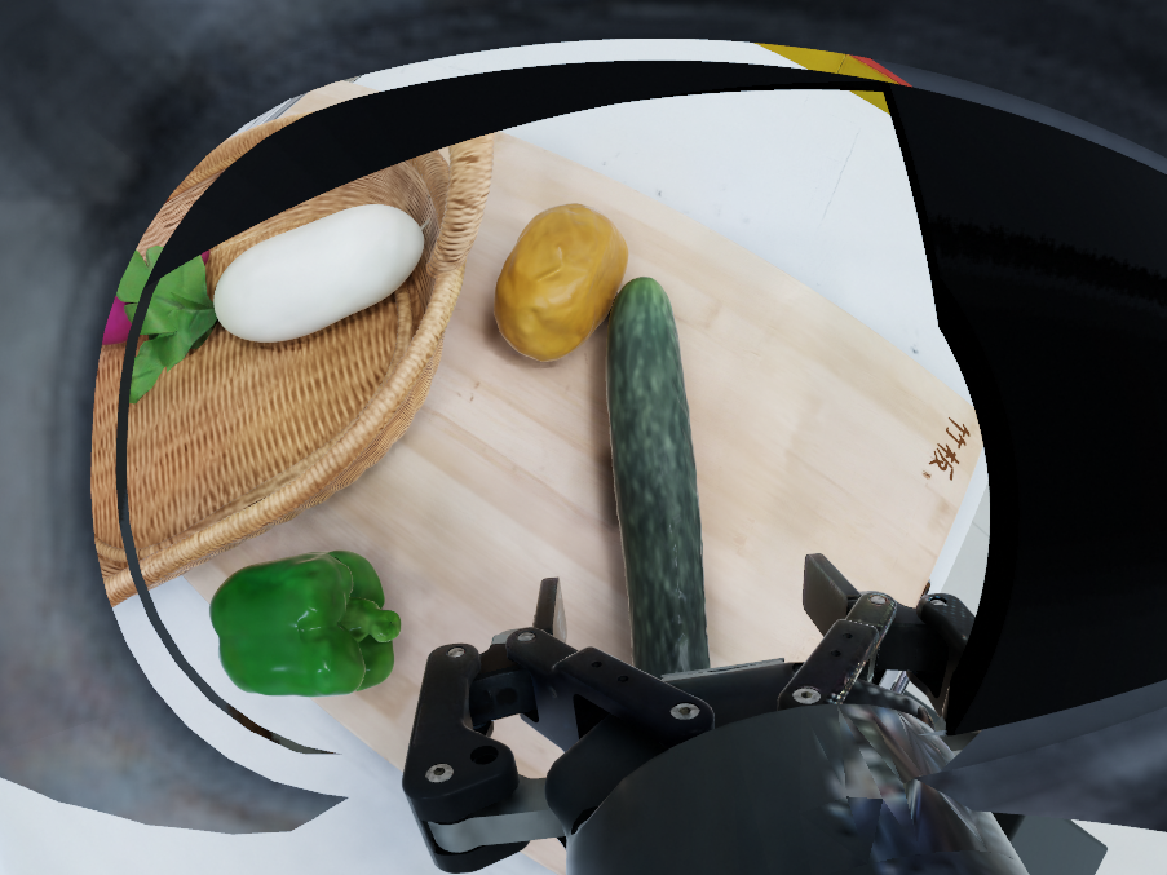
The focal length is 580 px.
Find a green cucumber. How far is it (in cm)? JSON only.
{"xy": [649, 384], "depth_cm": 25.5}
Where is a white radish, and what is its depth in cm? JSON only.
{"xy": [340, 266], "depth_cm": 25.6}
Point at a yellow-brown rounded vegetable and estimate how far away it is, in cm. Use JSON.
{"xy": [549, 257], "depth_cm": 24.4}
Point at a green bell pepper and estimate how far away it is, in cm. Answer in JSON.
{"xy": [323, 610], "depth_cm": 22.3}
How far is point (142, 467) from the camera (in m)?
0.275
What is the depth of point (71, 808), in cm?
25.6
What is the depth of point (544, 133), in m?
0.355
